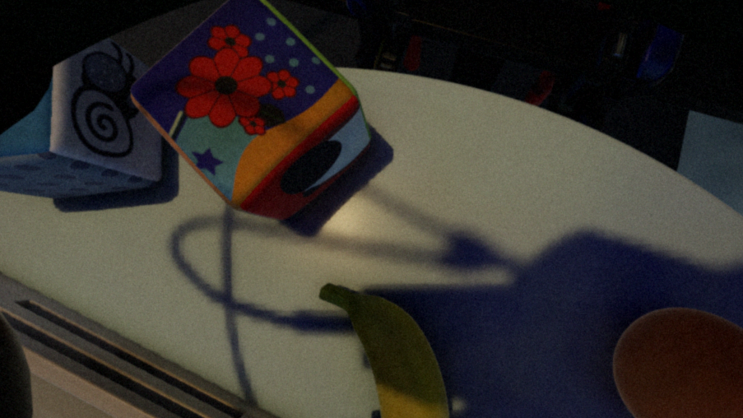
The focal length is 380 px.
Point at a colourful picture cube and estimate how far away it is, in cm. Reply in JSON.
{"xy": [251, 150], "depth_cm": 16.3}
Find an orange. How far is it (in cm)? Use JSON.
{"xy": [737, 394], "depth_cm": 16.0}
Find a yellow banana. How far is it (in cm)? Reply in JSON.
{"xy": [402, 406], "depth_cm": 19.3}
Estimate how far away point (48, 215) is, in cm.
24.4
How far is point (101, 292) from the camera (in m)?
0.238
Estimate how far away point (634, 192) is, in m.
0.243
